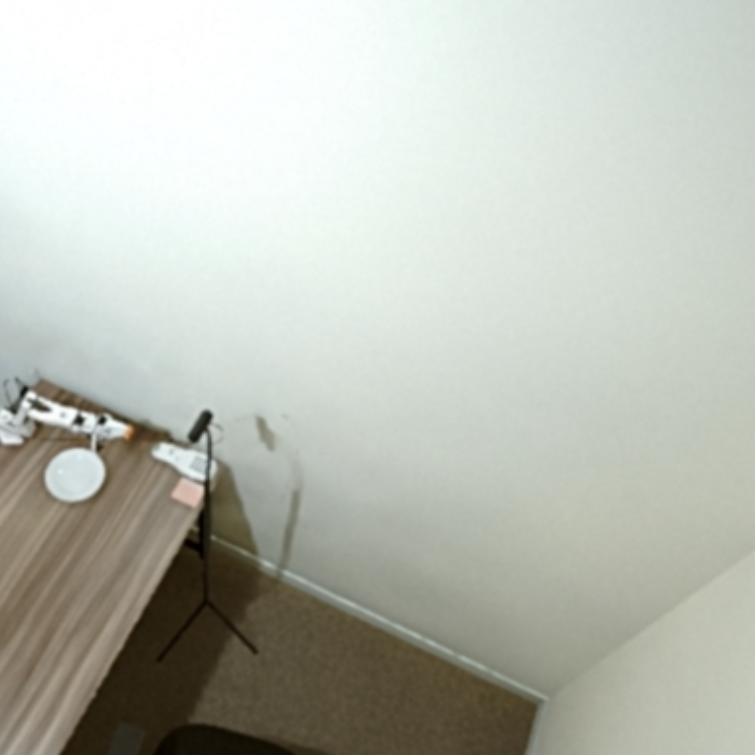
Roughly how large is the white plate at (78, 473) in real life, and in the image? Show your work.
True size ≈ 16.6 cm
Opposite edges: (49, 488), (100, 462)
Size in the image = √((100 - 49)² + (488 - 462)²) = 57 px
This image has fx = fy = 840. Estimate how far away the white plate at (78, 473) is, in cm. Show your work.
Distance from the camera = focal length · true size / size in the image = 840 · 16.6 / 57 = 244.6 cm
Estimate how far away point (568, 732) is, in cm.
259.5
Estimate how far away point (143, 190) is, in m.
1.837
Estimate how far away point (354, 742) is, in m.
2.891
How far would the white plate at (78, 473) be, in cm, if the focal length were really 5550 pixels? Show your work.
Distance from the camera = focal length · true size / size in the image = 5550 · 16.6 / 57 = 1616.3 cm
